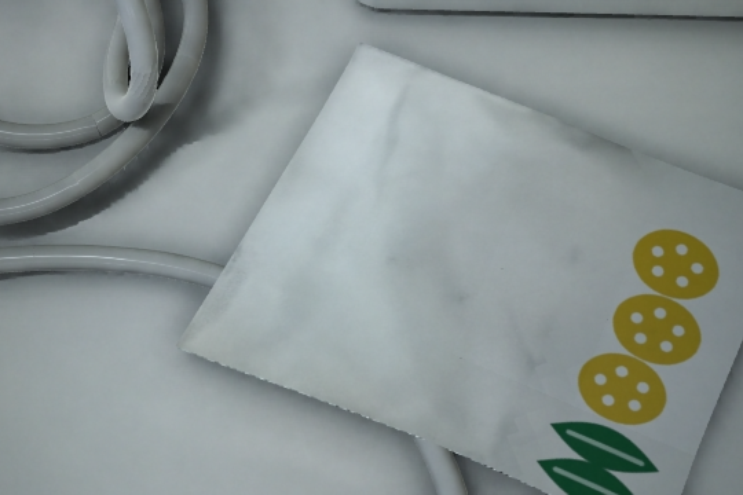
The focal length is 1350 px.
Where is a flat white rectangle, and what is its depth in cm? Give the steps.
Position in the image: (519, 321)
Edge pixels: (269, 194), (727, 374)
Span in the image = √((727 - 269)² + (374 - 194)²) = 492 px
Real span ≈ 15.0 cm
Depth = focal length × real span / span in the image = 1350 × 15.0 / 492 = 41.2 cm
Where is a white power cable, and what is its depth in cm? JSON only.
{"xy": [136, 46], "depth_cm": 38.8}
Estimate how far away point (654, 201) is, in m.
0.411
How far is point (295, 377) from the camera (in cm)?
39.7
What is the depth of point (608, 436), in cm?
38.7
